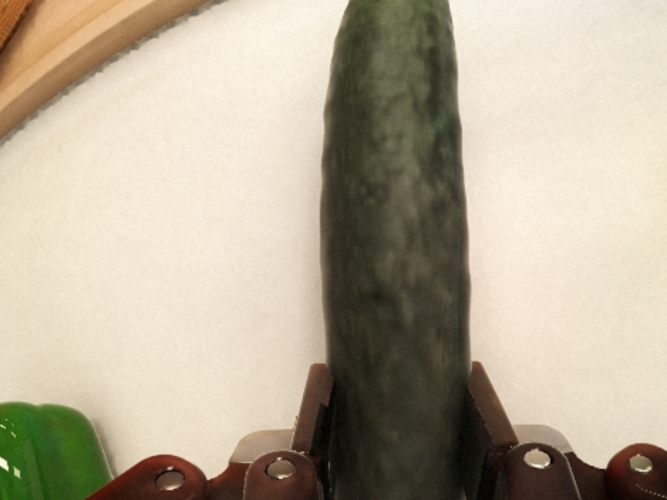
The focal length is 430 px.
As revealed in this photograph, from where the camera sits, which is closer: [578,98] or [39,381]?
[578,98]

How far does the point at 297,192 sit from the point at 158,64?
0.125m

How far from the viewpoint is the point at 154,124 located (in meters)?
0.199

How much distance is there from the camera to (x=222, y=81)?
0.636 feet

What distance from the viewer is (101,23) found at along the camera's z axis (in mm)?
211

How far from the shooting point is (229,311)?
6.35 inches

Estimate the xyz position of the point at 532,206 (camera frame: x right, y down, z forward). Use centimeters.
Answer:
(7.0, -1.6, 14.1)

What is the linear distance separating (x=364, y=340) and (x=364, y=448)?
0.080 ft

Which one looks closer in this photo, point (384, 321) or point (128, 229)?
point (384, 321)

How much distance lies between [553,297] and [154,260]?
6.25 inches

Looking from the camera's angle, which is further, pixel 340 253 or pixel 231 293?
pixel 231 293

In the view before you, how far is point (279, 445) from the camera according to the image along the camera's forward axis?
0.256 feet

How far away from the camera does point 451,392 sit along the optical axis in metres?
0.090

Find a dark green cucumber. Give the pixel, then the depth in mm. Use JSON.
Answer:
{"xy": [413, 347], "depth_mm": 89}

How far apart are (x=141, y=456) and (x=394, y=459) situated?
12.6cm

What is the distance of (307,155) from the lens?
170 mm

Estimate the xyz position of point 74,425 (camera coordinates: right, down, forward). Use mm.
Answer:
(-104, 68, 142)

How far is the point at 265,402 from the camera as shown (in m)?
0.148
